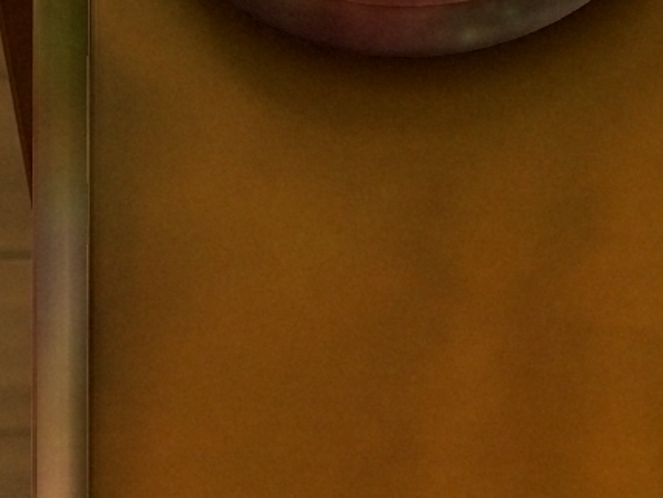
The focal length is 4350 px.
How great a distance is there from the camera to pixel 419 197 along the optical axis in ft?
1.363

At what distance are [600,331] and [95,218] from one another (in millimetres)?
49

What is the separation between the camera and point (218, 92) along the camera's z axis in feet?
1.376

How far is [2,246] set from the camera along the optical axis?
129.3 centimetres

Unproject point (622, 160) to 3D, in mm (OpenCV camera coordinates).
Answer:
(28, -9, 417)

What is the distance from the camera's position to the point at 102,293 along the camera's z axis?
0.412 metres

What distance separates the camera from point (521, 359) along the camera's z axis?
0.410 metres

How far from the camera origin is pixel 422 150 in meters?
0.417

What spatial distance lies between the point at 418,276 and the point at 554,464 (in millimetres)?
23

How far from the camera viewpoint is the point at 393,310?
1.350 ft

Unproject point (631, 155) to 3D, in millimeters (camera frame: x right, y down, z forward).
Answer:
(29, -9, 417)

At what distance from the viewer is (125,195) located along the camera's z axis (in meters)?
0.416

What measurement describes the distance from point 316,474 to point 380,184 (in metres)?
0.029

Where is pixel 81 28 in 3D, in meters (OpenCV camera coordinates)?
(-0.025, -0.022, 0.437)

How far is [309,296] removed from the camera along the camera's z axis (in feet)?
1.352

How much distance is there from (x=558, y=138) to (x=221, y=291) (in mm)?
36
